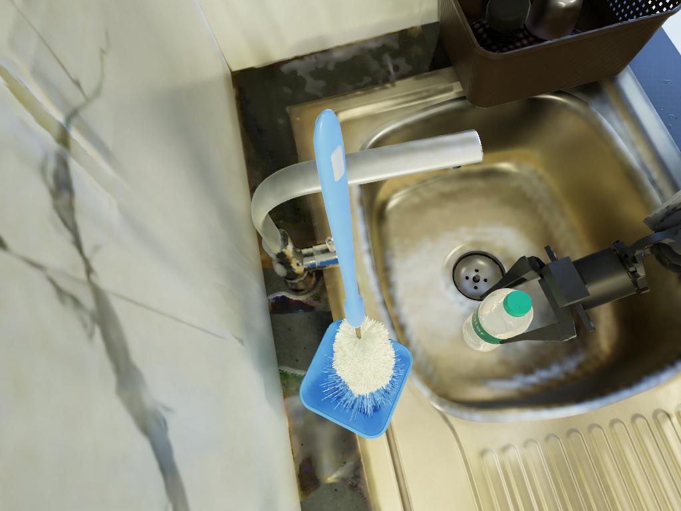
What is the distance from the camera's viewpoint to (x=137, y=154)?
0.249 m

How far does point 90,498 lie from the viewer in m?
0.147

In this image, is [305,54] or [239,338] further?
[305,54]

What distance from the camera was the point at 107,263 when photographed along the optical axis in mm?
191

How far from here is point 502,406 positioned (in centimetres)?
49.7

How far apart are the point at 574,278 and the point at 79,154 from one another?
1.347 ft

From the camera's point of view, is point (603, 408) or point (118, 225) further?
point (603, 408)

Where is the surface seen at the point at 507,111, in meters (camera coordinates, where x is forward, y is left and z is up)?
(0.606, -0.244, 0.211)

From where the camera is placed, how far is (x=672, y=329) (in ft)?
1.589

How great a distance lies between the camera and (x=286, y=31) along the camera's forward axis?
587 millimetres

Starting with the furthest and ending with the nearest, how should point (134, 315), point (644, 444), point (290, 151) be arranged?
point (290, 151), point (644, 444), point (134, 315)

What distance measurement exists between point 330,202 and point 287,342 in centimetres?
37.2

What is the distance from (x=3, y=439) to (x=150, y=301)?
0.107m

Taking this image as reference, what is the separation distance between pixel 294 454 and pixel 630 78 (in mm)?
640

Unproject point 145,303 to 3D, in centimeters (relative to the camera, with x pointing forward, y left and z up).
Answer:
(21.7, 10.2, -2.5)

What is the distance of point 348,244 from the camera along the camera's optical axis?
0.168 metres

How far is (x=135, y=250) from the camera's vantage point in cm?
21.9
